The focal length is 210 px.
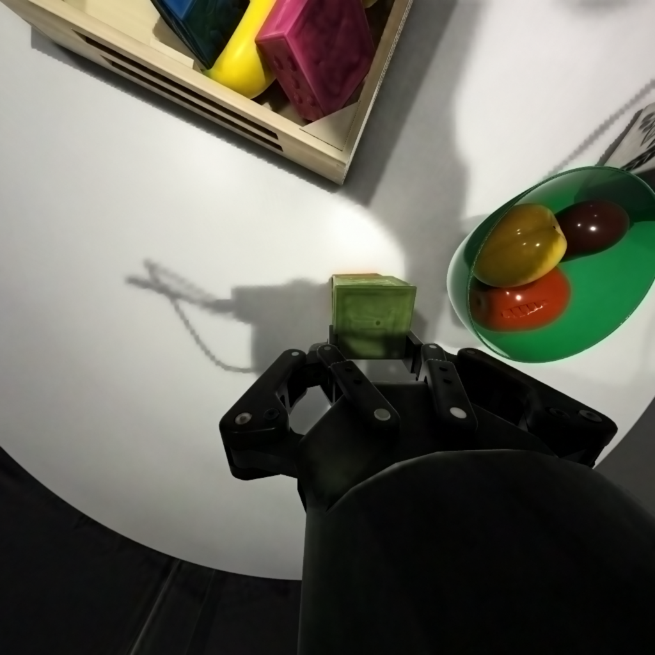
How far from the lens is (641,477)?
2.524 feet

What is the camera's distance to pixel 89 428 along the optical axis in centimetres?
31.5

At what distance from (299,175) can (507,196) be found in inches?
8.79

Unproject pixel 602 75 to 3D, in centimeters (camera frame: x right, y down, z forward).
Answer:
(25.5, -23.4, 19.3)

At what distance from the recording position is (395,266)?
9.65 inches

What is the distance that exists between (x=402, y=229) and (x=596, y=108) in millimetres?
205

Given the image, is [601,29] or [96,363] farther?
[96,363]

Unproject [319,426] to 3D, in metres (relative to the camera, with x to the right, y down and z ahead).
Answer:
(-0.003, 0.036, 0.074)

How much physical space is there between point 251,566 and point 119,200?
26.06 inches

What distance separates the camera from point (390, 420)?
0.07 metres

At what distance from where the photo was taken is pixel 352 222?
0.755 ft

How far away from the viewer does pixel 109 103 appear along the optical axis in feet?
0.64

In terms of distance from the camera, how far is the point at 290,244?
23.6 centimetres

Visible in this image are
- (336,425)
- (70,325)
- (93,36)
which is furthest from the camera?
(70,325)

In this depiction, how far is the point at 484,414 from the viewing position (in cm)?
7.8

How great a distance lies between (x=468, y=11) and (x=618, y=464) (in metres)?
1.47

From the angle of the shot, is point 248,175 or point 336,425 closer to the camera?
point 336,425
